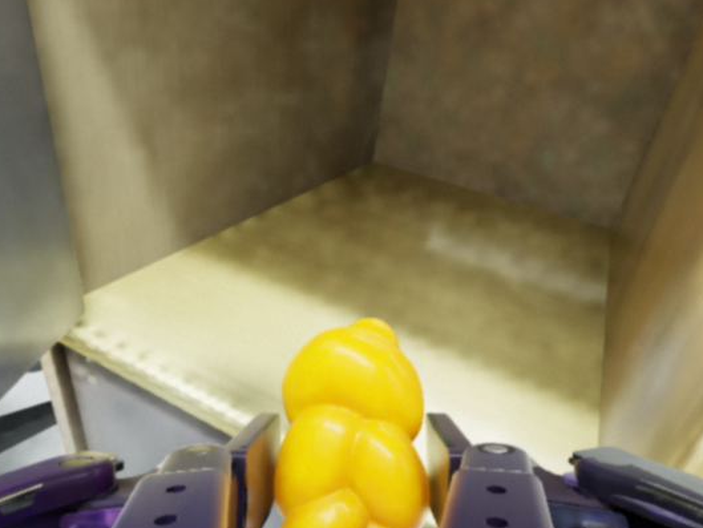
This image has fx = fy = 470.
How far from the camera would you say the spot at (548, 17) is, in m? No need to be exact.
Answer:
Estimated at 0.41m.
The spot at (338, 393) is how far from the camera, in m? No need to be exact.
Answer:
Its depth is about 0.11m.
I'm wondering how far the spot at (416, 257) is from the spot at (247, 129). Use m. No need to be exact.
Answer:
Best guess: 0.15m.
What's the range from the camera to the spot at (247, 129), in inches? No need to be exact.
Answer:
13in.
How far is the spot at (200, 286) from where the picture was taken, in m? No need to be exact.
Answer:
The spot at (200, 286) sits about 0.27m away.
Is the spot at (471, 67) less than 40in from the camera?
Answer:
yes
